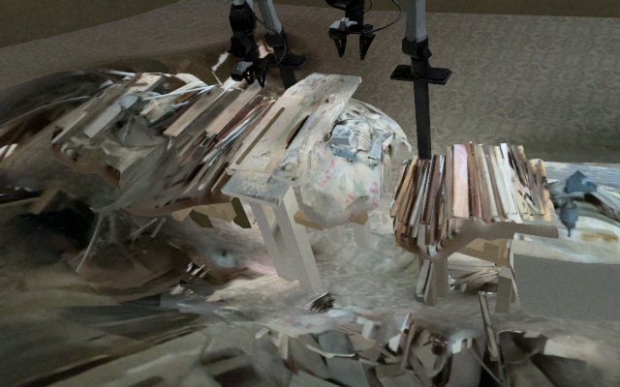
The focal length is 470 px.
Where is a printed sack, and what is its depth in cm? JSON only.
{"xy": [336, 193], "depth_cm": 146.8}
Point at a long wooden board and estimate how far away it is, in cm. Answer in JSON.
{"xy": [294, 163], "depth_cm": 150.5}
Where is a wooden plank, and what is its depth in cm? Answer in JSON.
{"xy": [243, 96], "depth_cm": 174.2}
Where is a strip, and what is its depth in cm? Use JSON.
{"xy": [404, 189], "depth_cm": 163.9}
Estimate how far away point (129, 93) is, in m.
1.978
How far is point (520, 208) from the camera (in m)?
1.379
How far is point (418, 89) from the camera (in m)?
1.786
